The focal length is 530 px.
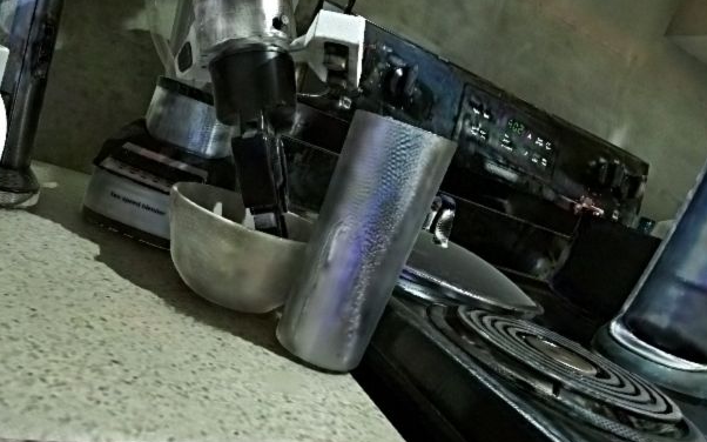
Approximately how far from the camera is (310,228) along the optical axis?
53.9 cm

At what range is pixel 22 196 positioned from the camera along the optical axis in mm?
480

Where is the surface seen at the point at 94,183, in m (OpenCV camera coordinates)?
(-0.276, -0.039, 0.537)

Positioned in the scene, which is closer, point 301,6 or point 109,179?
point 109,179

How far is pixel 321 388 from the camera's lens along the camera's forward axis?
0.376m

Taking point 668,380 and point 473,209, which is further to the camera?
point 473,209

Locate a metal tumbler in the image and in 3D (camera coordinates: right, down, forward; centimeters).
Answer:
(354,272), at (-0.2, 3.7, 38.6)

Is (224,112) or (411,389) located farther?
(224,112)

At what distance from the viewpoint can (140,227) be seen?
0.533 metres

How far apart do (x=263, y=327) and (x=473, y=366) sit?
0.175 m

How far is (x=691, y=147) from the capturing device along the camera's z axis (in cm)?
132.6

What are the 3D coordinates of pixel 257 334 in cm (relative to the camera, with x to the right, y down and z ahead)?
(-8.0, 9.3, 42.4)

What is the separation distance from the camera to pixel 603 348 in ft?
1.979

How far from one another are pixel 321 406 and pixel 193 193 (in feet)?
0.842

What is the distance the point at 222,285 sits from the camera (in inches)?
16.76

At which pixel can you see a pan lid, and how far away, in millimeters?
(442, 266), 563 millimeters

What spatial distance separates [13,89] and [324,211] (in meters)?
0.379

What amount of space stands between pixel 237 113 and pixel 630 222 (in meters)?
0.909

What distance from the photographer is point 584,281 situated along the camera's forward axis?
0.811 m
